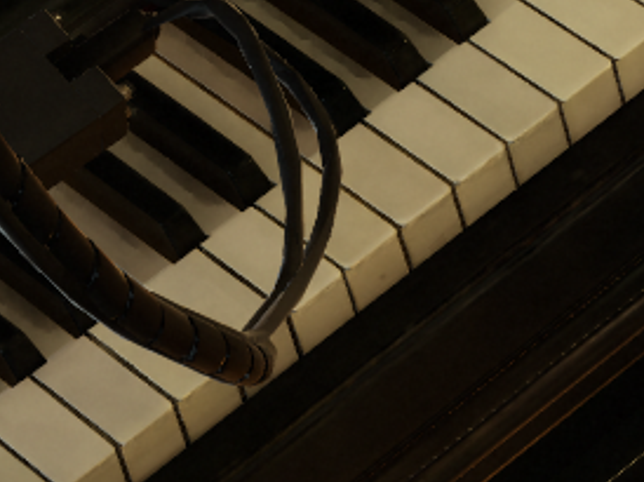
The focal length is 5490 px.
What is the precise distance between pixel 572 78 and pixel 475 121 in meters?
0.034

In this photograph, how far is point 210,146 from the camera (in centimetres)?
178.7

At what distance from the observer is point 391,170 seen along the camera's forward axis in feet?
5.825

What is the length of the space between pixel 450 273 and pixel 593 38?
96 millimetres

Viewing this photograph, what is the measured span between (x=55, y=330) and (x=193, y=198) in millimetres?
67

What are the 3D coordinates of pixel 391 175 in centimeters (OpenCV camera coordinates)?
(2.2, -2.1, 177.4)

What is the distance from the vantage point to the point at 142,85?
1.815m

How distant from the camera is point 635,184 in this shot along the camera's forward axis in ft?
5.855

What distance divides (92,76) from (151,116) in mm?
328

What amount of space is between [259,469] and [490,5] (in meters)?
0.189

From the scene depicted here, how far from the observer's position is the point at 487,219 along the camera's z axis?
5.833 ft

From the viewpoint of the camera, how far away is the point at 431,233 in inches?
69.70

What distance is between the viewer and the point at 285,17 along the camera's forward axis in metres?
1.837

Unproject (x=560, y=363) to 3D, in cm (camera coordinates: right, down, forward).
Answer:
(7.8, 4.0, 180.2)

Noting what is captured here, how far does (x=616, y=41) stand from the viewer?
179.3 cm

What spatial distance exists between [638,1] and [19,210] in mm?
599

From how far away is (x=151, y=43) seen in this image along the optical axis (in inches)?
58.76

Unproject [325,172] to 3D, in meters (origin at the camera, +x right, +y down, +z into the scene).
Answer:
(0.001, -0.018, 1.464)
